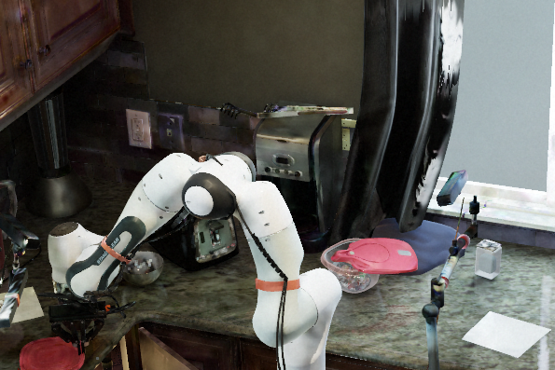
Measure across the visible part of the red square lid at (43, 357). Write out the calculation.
Actual size ≈ 15.5 cm
Edge pixels: (19, 360), (83, 353)
Size in the image = sqrt((83 - 19)^2 + (360 - 353)^2) = 64 px
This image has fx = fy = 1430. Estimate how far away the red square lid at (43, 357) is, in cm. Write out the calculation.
Depth = focal length * actual size / size in the image = 1430 * 15.5 / 64 = 346.3 cm
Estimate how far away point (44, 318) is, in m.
3.714
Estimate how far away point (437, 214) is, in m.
4.031
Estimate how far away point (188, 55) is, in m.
4.073
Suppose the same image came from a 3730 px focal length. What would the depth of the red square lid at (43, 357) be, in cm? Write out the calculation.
Depth = focal length * actual size / size in the image = 3730 * 15.5 / 64 = 903.4 cm
